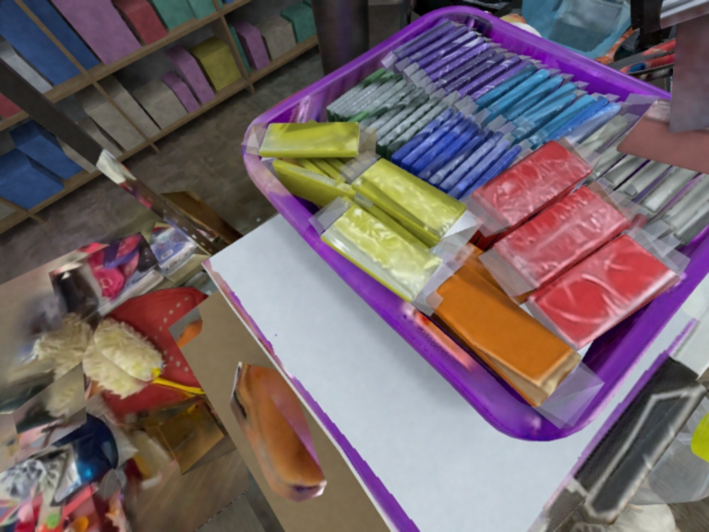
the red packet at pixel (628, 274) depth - 14.1 cm
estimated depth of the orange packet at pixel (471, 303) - 14.4 cm
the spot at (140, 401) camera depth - 78.1 cm
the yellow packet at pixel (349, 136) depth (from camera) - 19.2 cm
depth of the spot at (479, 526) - 16.3 cm
